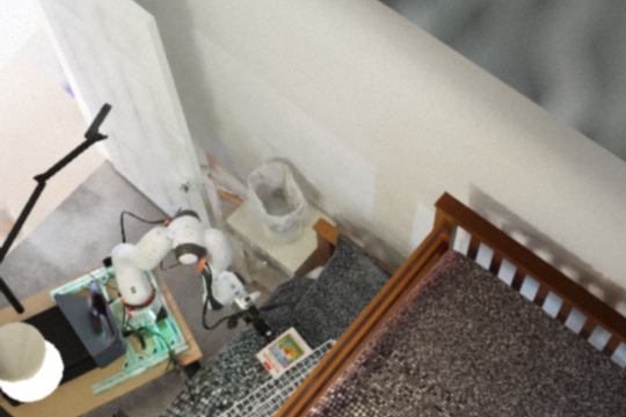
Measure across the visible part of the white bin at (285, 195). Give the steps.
Physical size ≈ 20.9 cm
Edges: (256, 213), (300, 191)
Size in the image = √((300 − 256)² + (213 − 191)²) = 49 px
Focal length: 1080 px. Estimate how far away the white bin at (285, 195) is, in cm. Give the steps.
Depth = focal length × physical size ÷ size in the image = 1080 × 20.9 ÷ 49 = 460.7 cm
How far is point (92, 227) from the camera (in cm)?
551.1
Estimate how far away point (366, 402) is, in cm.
344.2
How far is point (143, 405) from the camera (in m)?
5.09
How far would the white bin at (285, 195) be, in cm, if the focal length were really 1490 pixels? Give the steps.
Depth = focal length × physical size ÷ size in the image = 1490 × 20.9 ÷ 49 = 635.5 cm
